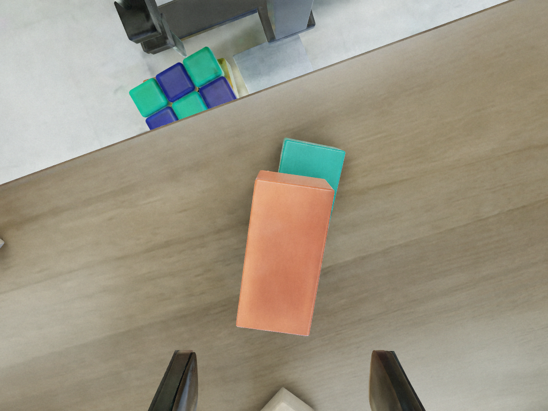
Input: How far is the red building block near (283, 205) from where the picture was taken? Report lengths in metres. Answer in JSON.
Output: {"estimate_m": 0.142}
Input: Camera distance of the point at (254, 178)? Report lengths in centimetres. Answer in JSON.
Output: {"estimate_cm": 21.5}
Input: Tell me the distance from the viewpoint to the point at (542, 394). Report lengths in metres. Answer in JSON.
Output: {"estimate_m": 0.242}
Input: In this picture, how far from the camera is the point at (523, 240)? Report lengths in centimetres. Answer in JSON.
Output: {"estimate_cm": 22.1}
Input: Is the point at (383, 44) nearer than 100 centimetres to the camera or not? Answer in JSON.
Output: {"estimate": true}
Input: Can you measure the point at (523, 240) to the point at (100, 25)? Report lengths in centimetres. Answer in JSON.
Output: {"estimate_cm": 92.8}
